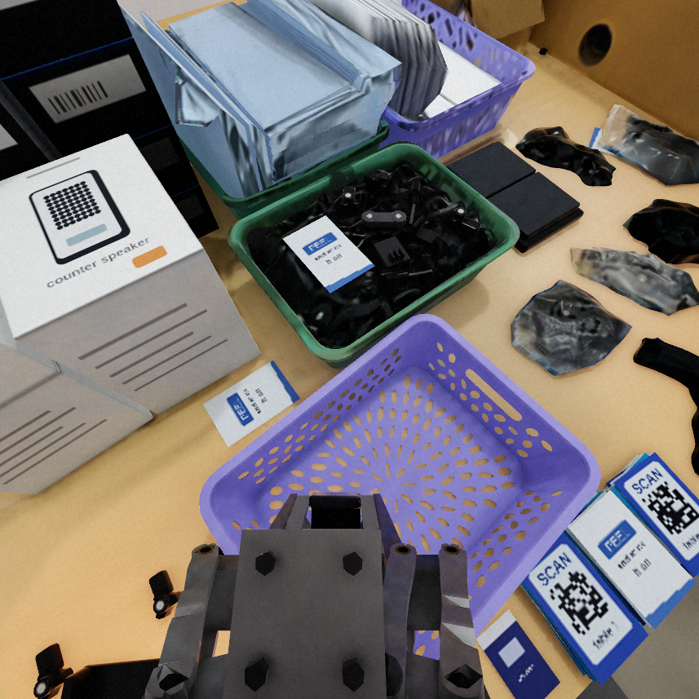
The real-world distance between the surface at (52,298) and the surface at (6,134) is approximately 4.9 inches.
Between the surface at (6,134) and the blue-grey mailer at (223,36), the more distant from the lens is the blue-grey mailer at (223,36).
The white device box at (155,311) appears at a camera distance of 8.8 inches.
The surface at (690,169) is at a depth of 17.7 inches.
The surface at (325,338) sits 11.6 inches from the camera.
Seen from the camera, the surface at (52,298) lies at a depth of 7.6 inches.
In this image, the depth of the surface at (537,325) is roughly 13.5 inches.
